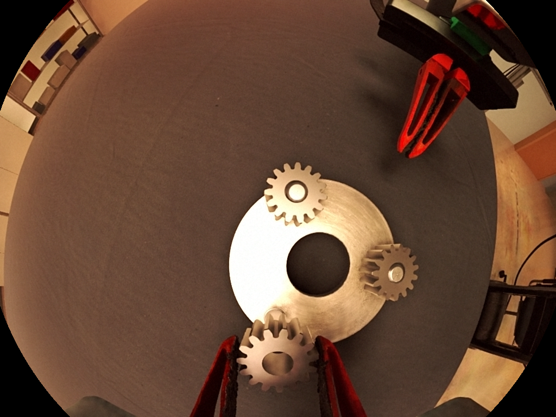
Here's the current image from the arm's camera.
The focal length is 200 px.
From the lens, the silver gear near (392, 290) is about 120 millimetres away.
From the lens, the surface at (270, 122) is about 180 millimetres away.
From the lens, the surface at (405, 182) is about 170 millimetres away.
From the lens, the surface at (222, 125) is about 180 millimetres away.
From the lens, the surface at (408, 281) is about 121 millimetres away.
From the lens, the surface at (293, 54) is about 201 millimetres away.
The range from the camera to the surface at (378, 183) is 169 millimetres.
